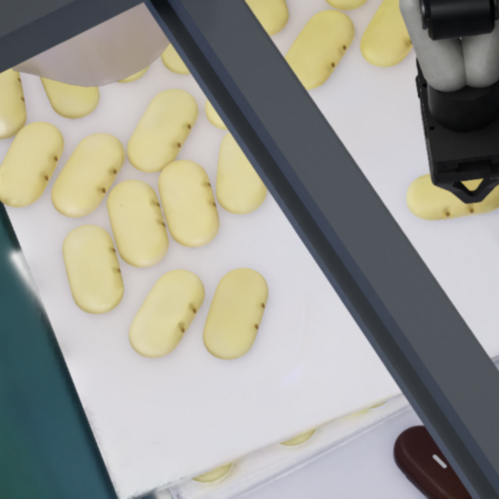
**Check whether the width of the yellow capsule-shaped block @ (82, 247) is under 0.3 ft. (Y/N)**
Y

